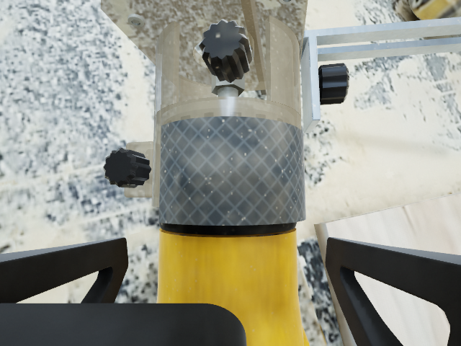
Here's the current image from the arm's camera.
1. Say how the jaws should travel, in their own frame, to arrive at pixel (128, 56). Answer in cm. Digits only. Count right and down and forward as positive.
-7.4, -10.3, 9.9
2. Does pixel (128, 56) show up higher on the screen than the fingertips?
yes
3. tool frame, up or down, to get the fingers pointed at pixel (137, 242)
down
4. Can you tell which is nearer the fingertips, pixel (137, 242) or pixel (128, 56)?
pixel (137, 242)
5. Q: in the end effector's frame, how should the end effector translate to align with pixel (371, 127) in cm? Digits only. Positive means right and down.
12.0, -5.1
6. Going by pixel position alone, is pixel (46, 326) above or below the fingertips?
below
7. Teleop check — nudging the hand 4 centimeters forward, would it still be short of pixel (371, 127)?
yes
